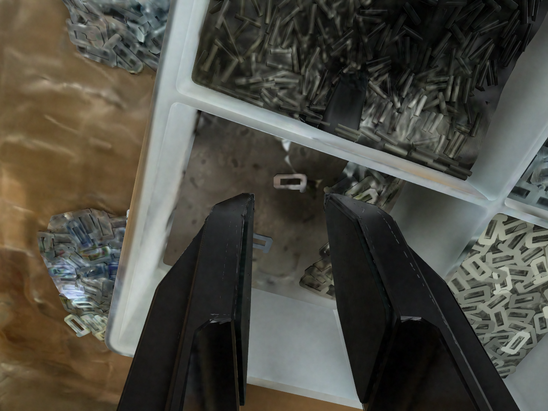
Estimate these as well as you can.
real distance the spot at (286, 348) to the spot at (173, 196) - 2.6 inches
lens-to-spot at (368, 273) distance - 2.5 inches
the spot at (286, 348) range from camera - 5.0 inches
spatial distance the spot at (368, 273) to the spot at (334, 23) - 2.3 inches
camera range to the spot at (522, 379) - 5.8 inches
